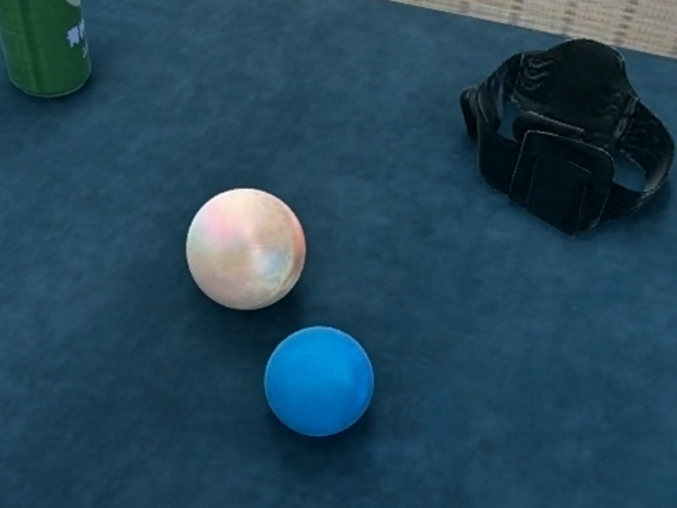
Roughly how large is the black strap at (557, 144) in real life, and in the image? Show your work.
Real size ≈ 11.9 cm
Endpoints: (489, 187), (637, 94)
Apparent size = sqrt((637 - 489)^2 + (187 - 94)^2) = 175 px
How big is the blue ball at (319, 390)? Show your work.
Real size ≈ 4.8 cm
Endpoints: (319, 327), (319, 436)
Apparent size = 436 - 327 = 109 px
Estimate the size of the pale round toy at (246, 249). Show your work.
Real size ≈ 6.2 cm
Endpoints: (246, 189), (246, 309)
Apparent size = 309 - 189 = 120 px
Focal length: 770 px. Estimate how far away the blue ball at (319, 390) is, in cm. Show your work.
Depth = focal length * real size / apparent size = 770 * 4.8 / 109 = 33.9 cm
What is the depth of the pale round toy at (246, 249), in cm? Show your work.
Depth = focal length * real size / apparent size = 770 * 6.2 / 120 = 39.8 cm
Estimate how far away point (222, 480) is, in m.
0.344
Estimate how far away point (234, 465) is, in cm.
35.0
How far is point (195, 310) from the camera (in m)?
0.415
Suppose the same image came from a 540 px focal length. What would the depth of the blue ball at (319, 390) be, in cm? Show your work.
Depth = focal length * real size / apparent size = 540 * 4.8 / 109 = 23.8 cm
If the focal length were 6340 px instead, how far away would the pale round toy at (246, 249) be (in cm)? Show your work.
Depth = focal length * real size / apparent size = 6340 * 6.2 / 120 = 327.6 cm
